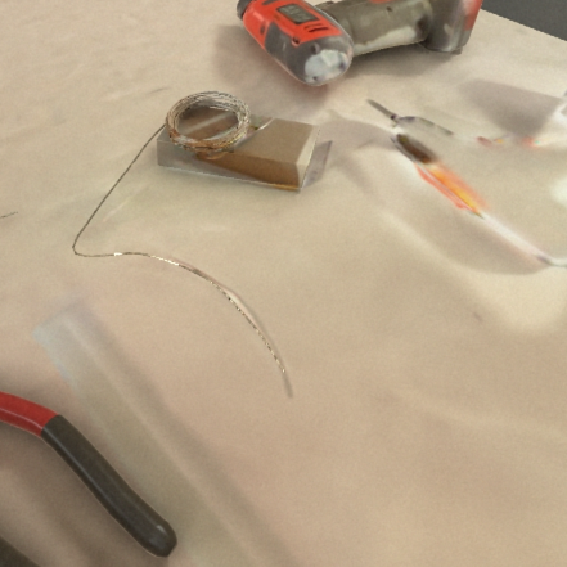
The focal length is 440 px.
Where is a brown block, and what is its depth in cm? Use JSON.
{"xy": [291, 154], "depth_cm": 26.9}
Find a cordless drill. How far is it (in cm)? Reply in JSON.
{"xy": [331, 27], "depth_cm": 32.7}
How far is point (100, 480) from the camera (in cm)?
16.3
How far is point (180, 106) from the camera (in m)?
0.283
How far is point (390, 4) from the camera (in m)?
0.360
